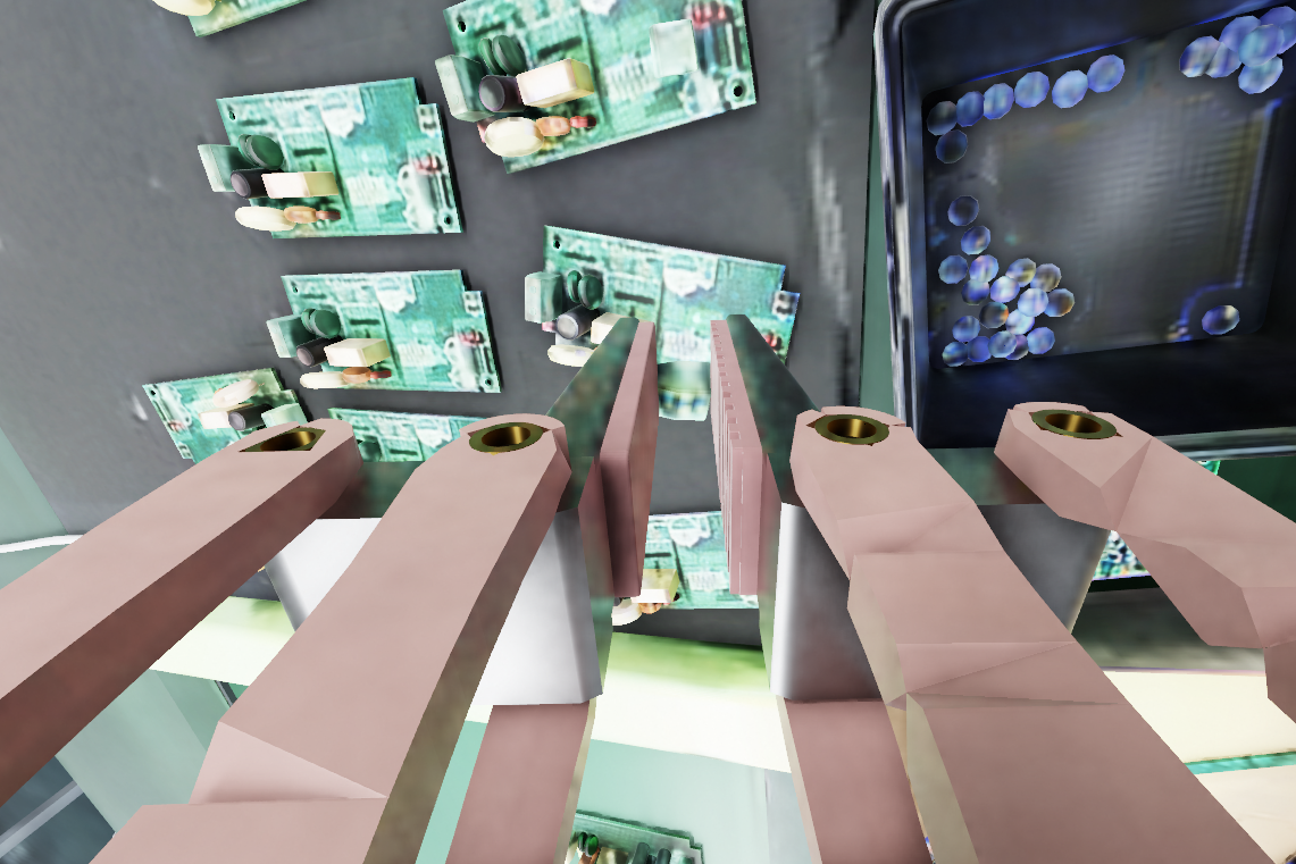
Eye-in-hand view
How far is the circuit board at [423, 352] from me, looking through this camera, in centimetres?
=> Around 21.6 centimetres
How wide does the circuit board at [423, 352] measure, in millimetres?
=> Around 47 millimetres
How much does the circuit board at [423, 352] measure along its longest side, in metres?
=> Around 0.087 metres
